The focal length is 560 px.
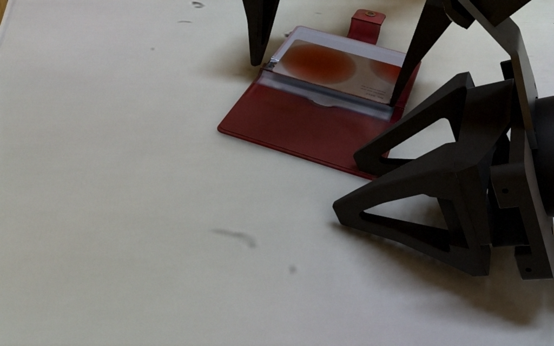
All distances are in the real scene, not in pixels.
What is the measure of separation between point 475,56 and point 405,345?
297 mm

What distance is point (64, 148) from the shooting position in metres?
0.33

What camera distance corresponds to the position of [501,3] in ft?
0.72

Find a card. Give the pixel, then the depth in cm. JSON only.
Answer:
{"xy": [381, 75], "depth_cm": 40.8}

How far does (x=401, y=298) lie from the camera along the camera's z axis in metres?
0.28

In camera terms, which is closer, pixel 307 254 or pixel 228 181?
pixel 307 254

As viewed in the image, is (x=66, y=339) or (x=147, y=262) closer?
(x=66, y=339)

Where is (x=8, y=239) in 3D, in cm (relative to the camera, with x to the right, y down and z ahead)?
(-13.4, 3.3, 27.9)

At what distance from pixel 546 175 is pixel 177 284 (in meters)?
0.17

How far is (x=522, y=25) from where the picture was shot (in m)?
0.52

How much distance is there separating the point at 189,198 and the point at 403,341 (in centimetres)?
13.6

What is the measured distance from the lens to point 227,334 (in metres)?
0.25

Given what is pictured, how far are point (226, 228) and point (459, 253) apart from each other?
118 millimetres

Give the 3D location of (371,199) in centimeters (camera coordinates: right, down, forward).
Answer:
(4.7, 1.3, 28.0)

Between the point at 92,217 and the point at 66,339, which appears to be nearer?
the point at 66,339

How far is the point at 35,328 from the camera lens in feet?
0.80

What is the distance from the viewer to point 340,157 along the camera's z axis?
0.35 metres

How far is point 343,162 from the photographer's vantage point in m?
0.34
